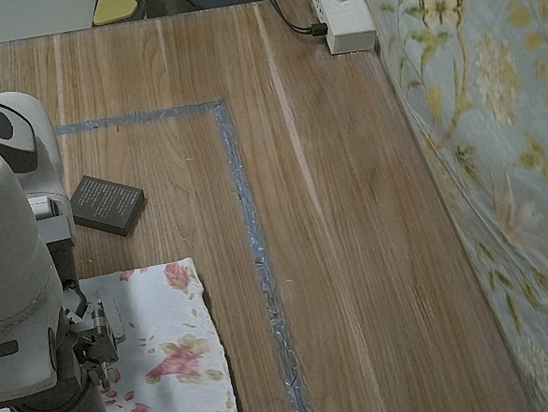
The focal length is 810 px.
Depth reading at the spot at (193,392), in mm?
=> approx. 943 mm
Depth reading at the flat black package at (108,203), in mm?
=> approx. 1119 mm
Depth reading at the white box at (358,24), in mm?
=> approx. 1299 mm
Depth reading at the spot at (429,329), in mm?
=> approx. 1030 mm
